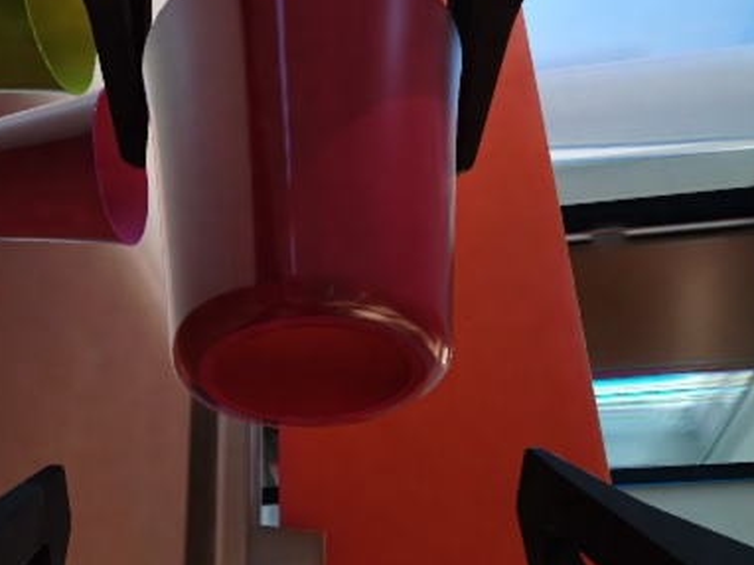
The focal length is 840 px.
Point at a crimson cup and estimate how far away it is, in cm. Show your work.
Position in the image: (314, 36)
Opposite edges: (155, 183), (455, 183)
Size in the image = 455 − 155 = 300 px
Real size ≈ 6.1 cm
Distance = focal length × real size ÷ size in the image = 840 × 6.1 ÷ 300 = 17.1 cm
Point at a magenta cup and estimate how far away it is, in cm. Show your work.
Position in the image: (40, 153)
Opposite edges: (24, 111), (62, 240)
Size in the image = √((62 − 24)² + (240 − 111)²) = 134 px
Real size ≈ 6.2 cm
Distance = focal length × real size ÷ size in the image = 840 × 6.2 ÷ 134 = 38.9 cm
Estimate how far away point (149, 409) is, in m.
0.677
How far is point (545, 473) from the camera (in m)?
0.141
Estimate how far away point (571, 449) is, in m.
0.781
